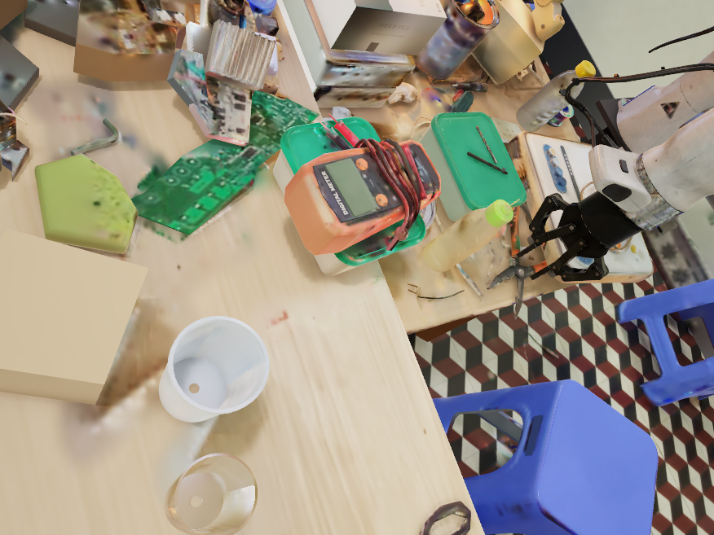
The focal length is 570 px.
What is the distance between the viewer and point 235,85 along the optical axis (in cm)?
64.9

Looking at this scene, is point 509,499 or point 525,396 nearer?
point 509,499

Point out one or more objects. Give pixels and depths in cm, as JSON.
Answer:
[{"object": "translucent cup", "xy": [215, 479], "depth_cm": 51.3}, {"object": "green capped bottle", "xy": [445, 243], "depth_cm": 78.9}, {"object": "green pentagonal block", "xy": [108, 217], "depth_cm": 54.4}]

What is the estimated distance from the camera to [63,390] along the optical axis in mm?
459

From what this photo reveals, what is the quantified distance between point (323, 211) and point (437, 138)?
0.384 metres

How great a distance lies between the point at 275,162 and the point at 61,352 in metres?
0.328

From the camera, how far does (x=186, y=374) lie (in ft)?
1.782

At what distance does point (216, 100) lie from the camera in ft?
2.071

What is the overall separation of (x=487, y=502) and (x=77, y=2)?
3.260ft

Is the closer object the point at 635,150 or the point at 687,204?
the point at 687,204

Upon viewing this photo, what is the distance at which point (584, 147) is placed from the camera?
1.071 meters

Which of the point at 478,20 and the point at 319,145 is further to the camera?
the point at 478,20

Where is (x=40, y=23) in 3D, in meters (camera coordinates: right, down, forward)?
(-0.326, -0.252, 0.604)

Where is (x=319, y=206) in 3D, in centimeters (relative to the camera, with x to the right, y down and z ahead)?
(-3.6, -5.8, 54.4)

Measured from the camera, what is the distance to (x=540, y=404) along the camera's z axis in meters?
1.090

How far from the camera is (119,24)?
0.594 meters

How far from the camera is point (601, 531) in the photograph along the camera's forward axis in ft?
3.247

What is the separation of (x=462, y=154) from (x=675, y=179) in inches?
12.17
